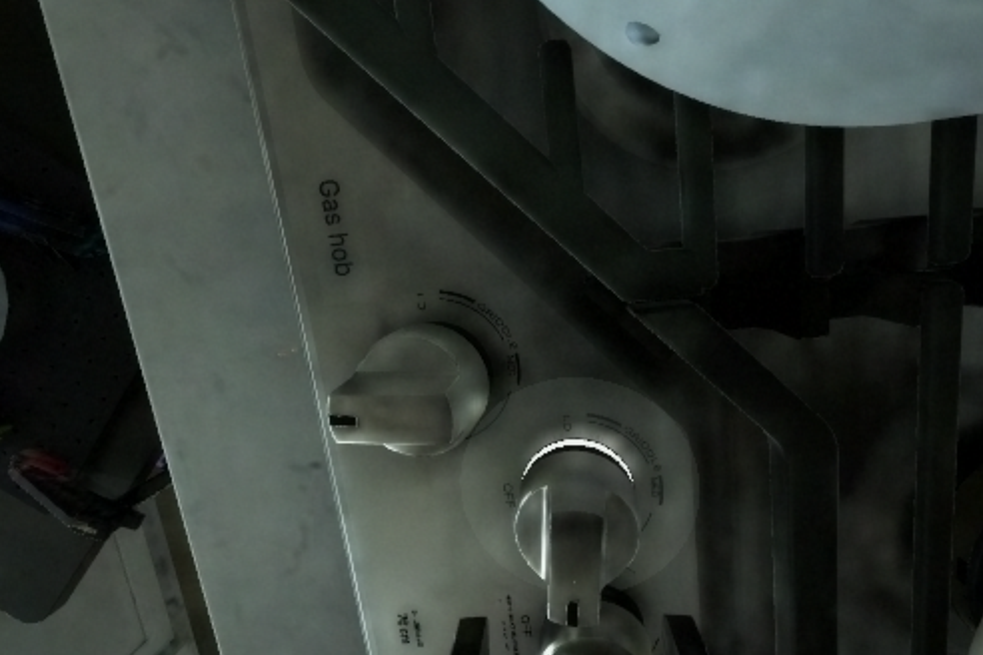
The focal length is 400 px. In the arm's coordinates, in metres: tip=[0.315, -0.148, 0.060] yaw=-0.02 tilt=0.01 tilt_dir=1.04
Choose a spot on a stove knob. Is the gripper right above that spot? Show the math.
Stove knob: pixel (560, 498)
Going straight down, the gripper lands at: (570, 589)
Gap right in the picture: about -0.002 m
Gap up in the picture: about 0.024 m
Picture right, in the arm's axes = (cos(yaw), sin(yaw)) = (cos(-0.02), sin(-0.02)) = (1.000, -0.020)
Picture up, in the arm's axes = (-sin(yaw), cos(yaw)) = (0.020, 1.000)
Move = gap right * picture right + gap up * picture up = -0.002 * (1.000, -0.020) + 0.024 * (0.020, 1.000) = (-0.002, 0.024) m
Target = tip + move = (0.315, -0.148) + (-0.002, 0.024) = (0.313, -0.124) m
Length of the move = sqrt((-0.002)^2 + 0.024^2) = 0.024 m
Lined up (within 0.02 m)? 0.024 >= 0.02, so no
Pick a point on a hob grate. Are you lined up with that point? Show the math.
Hob grate: pixel (818, 482)
Going straight down, the gripper lands at: (570, 589)
Gap right in the picture: about 0.074 m
Gap up in the picture: about 0.028 m
Picture right, in the arm's axes = (cos(yaw), sin(yaw)) = (cos(-0.02), sin(-0.02)) = (1.000, -0.020)
Picture up, in the arm's axes = (-sin(yaw), cos(yaw)) = (0.020, 1.000)
Move = gap right * picture right + gap up * picture up = 0.074 * (1.000, -0.020) + 0.028 * (0.020, 1.000) = (0.075, 0.027) m
Target = tip + move = (0.315, -0.148) + (0.075, 0.027) = (0.390, -0.121) m
Length of the move = sqrt(0.075^2 + 0.027^2) = 0.080 m
Lined up (within 0.02 m)? 0.080 >= 0.02, so no
